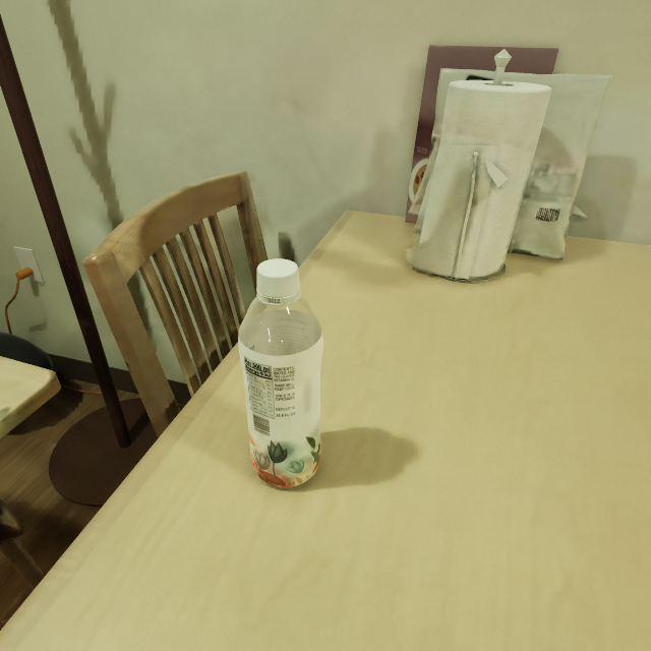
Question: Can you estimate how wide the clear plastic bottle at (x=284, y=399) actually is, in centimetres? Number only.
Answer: 6.1

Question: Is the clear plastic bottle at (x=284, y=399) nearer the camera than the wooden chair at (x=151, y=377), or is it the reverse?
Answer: clear plastic bottle

